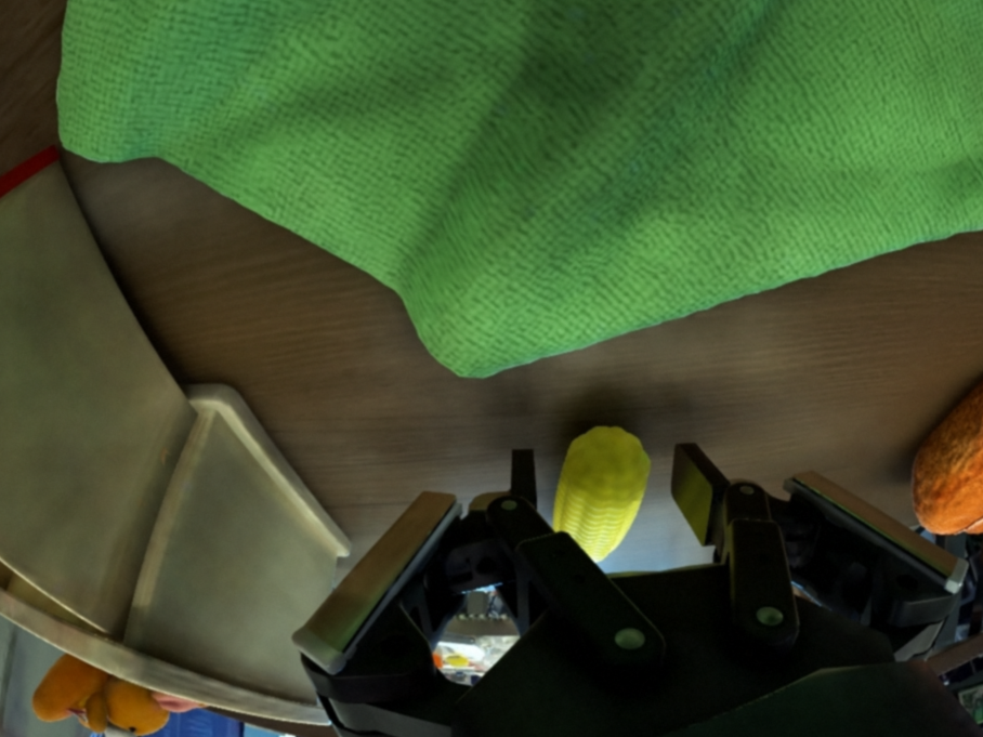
what's the in-plane offset to the spot at <775, 433> from the tool tip's line

3.0 inches to the right; 0.2 inches up

how far is the spot at <799, 422> away from the gripper tips

Approx. 3.4 inches

Sideways adjustment for the spot at <656, 536>?

1.9 inches to the right

What forward distance along the tool axis separates the fingertips from the spot at <775, 433>?

Approx. 0.4 inches

Give the depth of the spot at <656, 536> relative to the camera.

Approx. 10.2 inches

